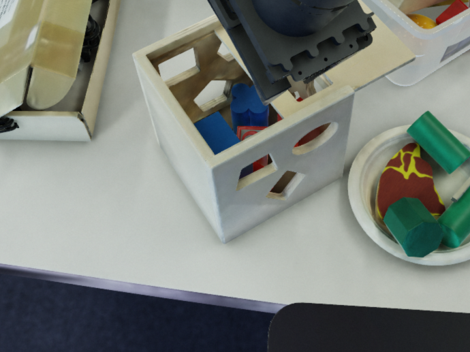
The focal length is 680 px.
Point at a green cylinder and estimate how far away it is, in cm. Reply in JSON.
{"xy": [456, 156], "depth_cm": 64.7}
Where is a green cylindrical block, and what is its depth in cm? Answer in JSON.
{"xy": [457, 213], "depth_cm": 61.2}
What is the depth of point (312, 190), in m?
0.658
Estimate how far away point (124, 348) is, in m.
1.347
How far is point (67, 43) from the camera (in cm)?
63.6
